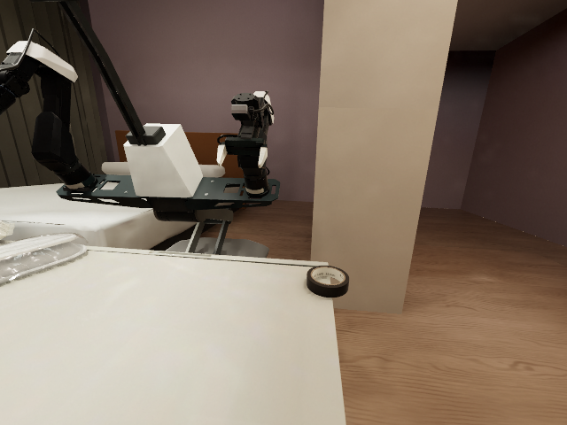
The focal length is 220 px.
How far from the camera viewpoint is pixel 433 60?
83.3cm

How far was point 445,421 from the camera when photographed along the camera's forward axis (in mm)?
653

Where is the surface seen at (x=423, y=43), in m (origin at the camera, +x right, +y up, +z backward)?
(0.558, 0.670, -0.826)

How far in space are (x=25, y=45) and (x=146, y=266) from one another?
865mm

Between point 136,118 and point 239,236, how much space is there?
1.65 metres

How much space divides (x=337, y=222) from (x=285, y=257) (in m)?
0.82

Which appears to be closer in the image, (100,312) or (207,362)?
(207,362)

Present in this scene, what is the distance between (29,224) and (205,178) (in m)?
1.10

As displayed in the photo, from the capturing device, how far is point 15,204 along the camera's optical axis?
163.0cm

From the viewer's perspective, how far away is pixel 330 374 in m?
0.19

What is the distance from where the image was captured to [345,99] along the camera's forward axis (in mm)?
918

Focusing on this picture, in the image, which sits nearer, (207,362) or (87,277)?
(207,362)

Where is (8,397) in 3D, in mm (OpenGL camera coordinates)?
(-207, -140, -177)

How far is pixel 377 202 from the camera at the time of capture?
3.280 ft

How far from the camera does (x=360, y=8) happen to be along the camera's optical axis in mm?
833

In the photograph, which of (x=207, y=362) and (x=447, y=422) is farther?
(x=447, y=422)

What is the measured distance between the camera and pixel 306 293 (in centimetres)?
30.0
